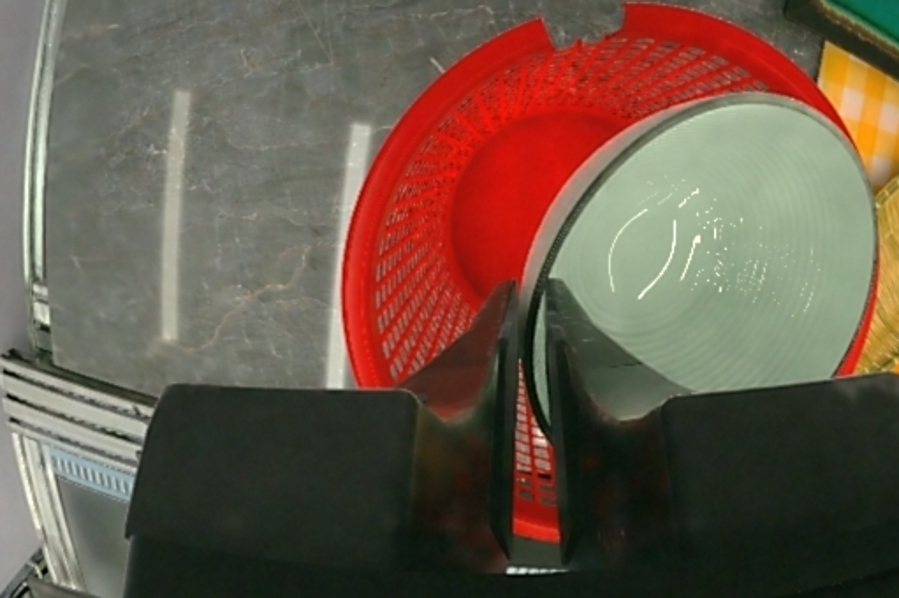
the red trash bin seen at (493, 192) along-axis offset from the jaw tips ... 21.9 centimeters.
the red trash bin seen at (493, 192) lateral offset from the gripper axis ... 1.8 centimeters left.
